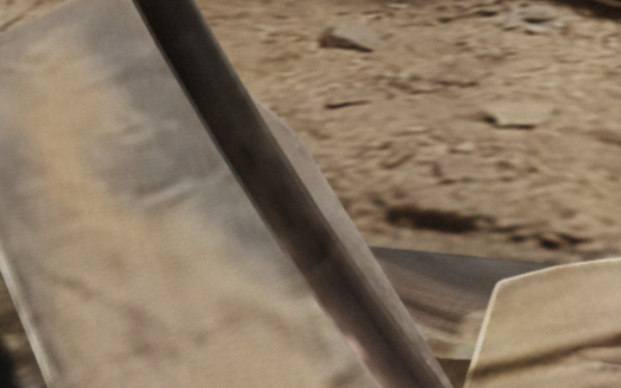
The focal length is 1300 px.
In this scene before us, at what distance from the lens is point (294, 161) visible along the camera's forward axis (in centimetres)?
28.9

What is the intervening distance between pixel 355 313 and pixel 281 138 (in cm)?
15.7

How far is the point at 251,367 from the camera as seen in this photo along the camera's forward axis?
23.8 cm

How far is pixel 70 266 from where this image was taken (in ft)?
0.908

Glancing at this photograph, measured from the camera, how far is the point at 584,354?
0.245 metres

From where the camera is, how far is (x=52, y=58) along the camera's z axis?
0.354 metres

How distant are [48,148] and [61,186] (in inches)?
0.73

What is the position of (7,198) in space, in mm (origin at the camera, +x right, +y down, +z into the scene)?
(-70, 1, 304)

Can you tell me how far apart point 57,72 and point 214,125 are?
21.6 centimetres

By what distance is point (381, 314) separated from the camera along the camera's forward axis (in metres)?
0.144

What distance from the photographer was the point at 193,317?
9.99 inches

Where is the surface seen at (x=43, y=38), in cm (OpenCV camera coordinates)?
(-7.5, -4.4, 36.5)

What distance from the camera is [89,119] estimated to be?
32.3 cm

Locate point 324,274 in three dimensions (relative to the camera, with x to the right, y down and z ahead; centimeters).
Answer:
(0.2, 0.9, 14.2)

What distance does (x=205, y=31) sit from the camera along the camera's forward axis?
0.138 metres
